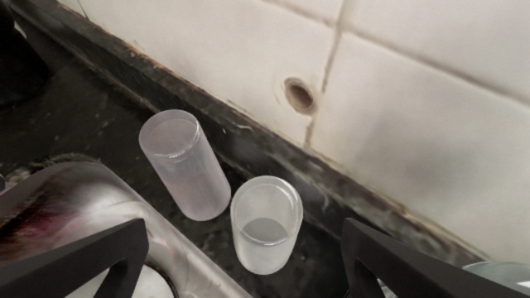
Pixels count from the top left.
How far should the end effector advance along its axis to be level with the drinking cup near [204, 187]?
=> ~0.129m
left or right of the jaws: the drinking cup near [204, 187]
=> Left
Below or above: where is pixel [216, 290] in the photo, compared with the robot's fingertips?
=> Below
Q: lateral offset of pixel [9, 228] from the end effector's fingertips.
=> 0.345m left
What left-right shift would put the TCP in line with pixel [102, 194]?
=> 0.268m left
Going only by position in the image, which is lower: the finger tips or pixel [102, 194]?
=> The finger tips
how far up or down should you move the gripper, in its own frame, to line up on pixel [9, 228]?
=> 0.161m down
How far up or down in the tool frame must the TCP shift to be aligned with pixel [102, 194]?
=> 0.157m down
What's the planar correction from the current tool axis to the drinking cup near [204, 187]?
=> 0.048m left and 0.052m down
